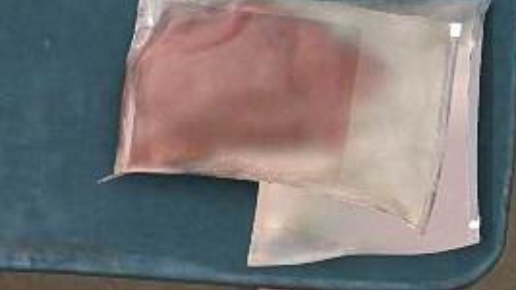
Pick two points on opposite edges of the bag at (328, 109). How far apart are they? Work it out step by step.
True span ~ 27.9 cm
Edge pixels: (124, 75), (448, 130)
Apparent span = sqrt((448 - 124)**2 + (130 - 75)**2) = 329 px
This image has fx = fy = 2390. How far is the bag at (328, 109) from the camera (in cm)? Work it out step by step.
Distance = focal length * true span / apparent span = 2390 * 27.9 / 329 = 202.7 cm
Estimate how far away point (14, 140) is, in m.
2.04
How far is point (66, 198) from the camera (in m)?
2.03
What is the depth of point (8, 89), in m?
2.05
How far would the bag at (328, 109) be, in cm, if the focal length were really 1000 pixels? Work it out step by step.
Distance = focal length * true span / apparent span = 1000 * 27.9 / 329 = 84.8 cm
